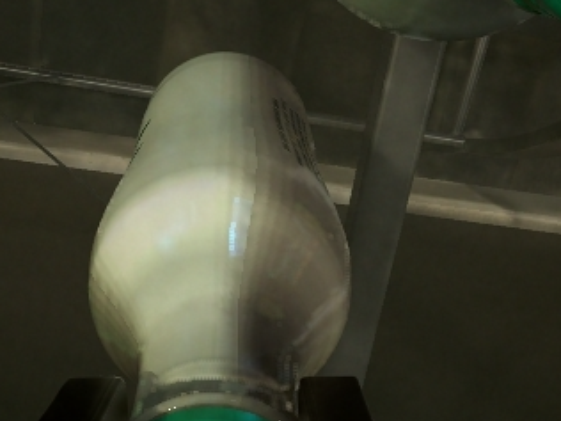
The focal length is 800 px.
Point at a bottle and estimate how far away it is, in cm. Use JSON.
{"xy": [189, 317], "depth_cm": 11.5}
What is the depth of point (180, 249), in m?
0.124
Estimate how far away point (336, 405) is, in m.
0.090
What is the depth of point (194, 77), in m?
0.198
